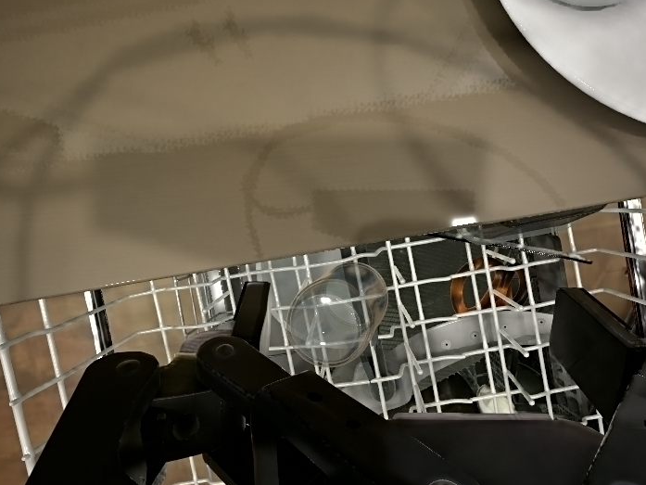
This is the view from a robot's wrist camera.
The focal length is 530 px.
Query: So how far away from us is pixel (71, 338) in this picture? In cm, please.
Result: 118.3
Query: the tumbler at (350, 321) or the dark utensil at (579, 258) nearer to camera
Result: tumbler
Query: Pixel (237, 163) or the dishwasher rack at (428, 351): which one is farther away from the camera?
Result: dishwasher rack at (428, 351)
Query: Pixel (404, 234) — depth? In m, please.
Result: 0.213
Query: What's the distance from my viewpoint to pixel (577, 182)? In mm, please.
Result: 208
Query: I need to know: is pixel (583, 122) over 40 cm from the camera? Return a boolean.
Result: false
